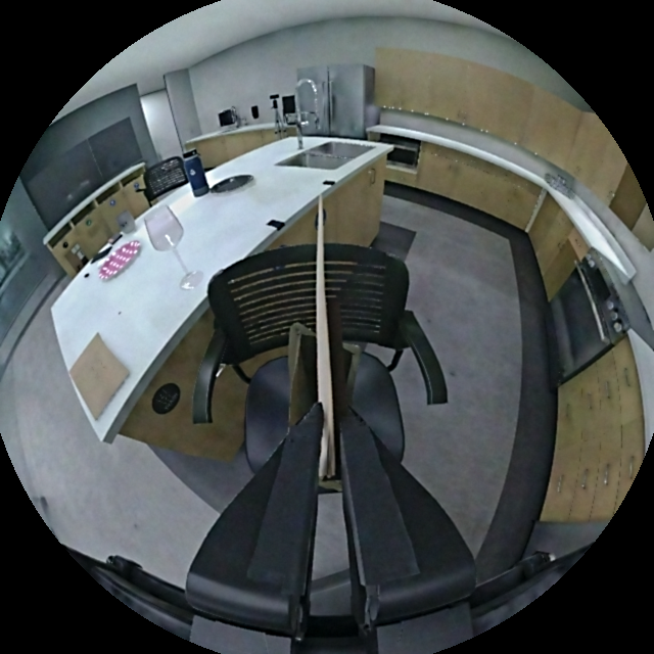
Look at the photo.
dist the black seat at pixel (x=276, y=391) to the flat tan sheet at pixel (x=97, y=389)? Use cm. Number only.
54.3
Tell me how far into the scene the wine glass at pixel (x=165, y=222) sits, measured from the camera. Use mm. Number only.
388
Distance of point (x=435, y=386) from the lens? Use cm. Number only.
46.2
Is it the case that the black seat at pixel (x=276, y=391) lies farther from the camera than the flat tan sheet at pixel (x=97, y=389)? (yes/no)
yes
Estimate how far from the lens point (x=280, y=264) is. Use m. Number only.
0.484
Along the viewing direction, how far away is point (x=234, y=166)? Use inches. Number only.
46.6
